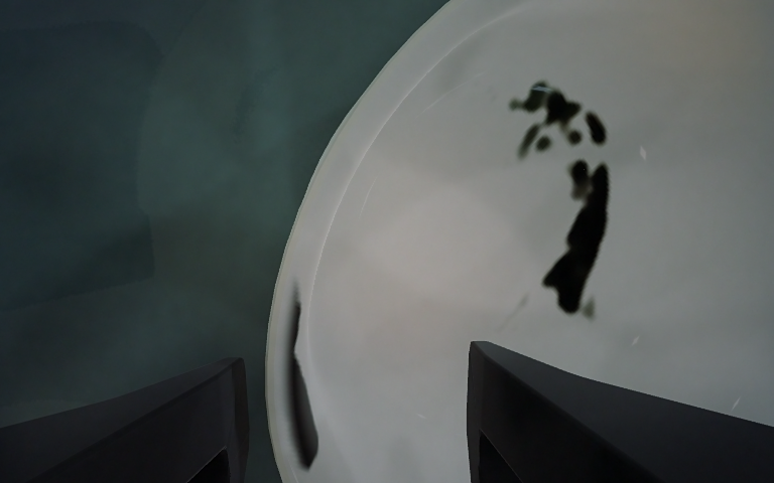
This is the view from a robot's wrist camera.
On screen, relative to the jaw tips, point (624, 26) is higher.
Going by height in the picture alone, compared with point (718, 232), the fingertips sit lower.
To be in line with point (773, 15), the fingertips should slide 65 mm to the right.
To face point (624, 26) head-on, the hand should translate 46 mm to the right and 47 mm up.
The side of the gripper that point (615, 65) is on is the right.
